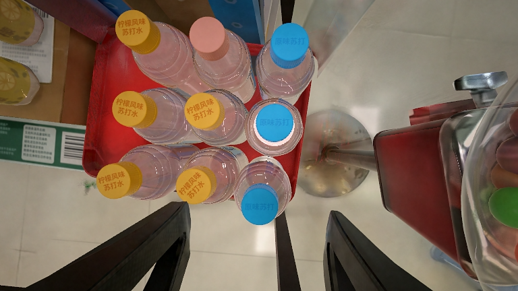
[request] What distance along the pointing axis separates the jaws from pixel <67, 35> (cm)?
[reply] 28.9 centimetres
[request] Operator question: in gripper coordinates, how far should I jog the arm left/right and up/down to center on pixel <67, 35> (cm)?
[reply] Left: 28.8 centimetres, up: 4.7 centimetres
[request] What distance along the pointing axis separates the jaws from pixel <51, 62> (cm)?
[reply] 27.1 centimetres
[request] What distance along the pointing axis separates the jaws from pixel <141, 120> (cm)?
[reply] 10.9 centimetres
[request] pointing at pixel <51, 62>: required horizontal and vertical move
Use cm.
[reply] Left: 31.1 centimetres, up: 1.3 centimetres
